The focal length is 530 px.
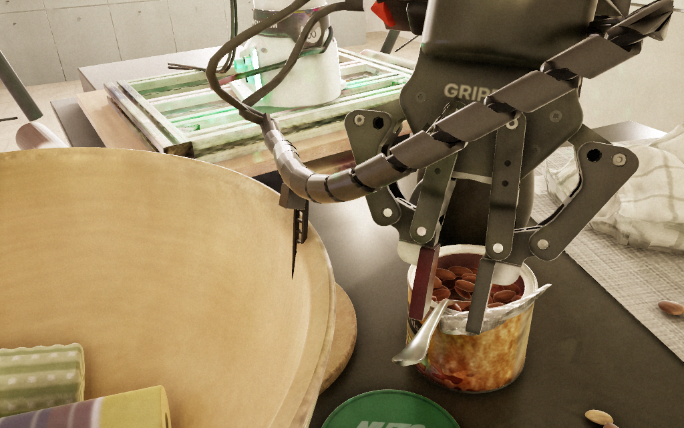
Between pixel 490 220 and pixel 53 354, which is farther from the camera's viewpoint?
pixel 53 354

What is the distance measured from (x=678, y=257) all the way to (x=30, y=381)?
0.507m

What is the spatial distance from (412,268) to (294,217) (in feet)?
0.524

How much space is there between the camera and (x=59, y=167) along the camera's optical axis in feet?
1.080

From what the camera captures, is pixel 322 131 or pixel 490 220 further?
pixel 322 131

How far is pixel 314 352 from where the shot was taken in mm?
175

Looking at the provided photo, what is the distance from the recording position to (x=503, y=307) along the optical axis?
1.067 ft

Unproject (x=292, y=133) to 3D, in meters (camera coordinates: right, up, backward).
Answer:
(-0.075, 0.123, -0.816)

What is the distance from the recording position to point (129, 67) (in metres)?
1.484

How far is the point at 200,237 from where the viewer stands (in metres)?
0.321

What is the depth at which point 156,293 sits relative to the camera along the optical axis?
1.103 feet

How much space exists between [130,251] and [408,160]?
245 mm

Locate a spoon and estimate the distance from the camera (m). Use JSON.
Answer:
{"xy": [423, 342], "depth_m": 0.277}

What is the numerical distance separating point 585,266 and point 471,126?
0.379 m

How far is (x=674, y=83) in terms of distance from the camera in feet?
2.806

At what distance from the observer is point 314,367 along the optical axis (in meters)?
0.168

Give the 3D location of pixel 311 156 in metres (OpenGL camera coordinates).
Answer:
(-0.046, 0.087, -0.806)
